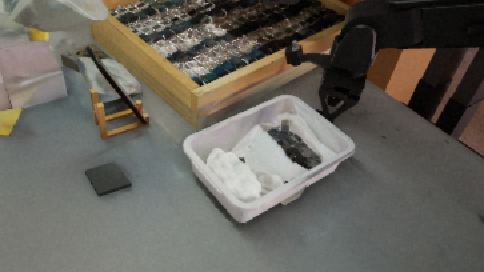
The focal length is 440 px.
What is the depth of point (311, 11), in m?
1.008
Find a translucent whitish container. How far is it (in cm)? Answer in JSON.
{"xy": [55, 3], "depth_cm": 83.4}
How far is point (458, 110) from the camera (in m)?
1.177
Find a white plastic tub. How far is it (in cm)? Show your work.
Pixel: (204, 139)
Edge pixels: (205, 186), (324, 117)
Span in pixels = sqrt((324 - 205)^2 + (186 - 117)^2) = 138 px
True span: about 23.3 cm
Depth = focal length * true span / span in pixels = 440 * 23.3 / 138 = 74.3 cm
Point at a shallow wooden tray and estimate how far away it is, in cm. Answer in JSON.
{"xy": [179, 83], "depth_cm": 77.2}
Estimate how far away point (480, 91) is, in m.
1.140
